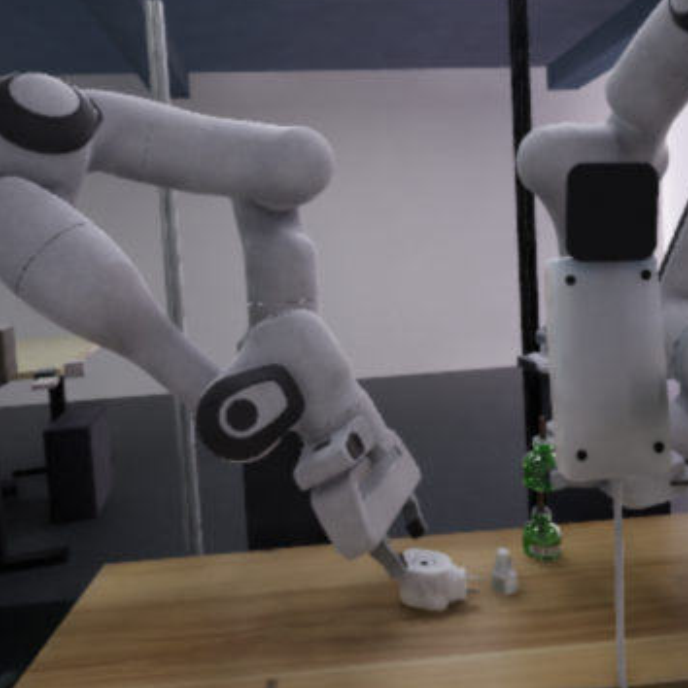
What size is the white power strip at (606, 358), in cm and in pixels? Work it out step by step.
Real span ≈ 17.3 cm
Edges: (600, 262), (615, 477)
Apparent span = √((615 − 600)² + (477 − 262)²) = 216 px
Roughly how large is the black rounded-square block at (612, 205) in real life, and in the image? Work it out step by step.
Real span ≈ 7.5 cm
Edges: (612, 163), (612, 261)
Apparent span = 261 − 163 = 98 px
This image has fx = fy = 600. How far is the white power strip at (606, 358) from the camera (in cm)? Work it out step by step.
Depth = focal length × real span ÷ apparent span = 600 × 17.3 ÷ 216 = 48.1 cm
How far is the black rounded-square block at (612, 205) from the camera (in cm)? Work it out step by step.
Depth = focal length × real span ÷ apparent span = 600 × 7.5 ÷ 98 = 45.9 cm
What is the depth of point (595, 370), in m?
0.477
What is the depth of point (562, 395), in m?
0.477
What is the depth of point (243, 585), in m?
0.692
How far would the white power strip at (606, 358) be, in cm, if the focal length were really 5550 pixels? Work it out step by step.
Depth = focal length × real span ÷ apparent span = 5550 × 17.3 ÷ 216 = 444.5 cm
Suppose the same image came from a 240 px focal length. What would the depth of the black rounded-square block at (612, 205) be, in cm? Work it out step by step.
Depth = focal length × real span ÷ apparent span = 240 × 7.5 ÷ 98 = 18.4 cm
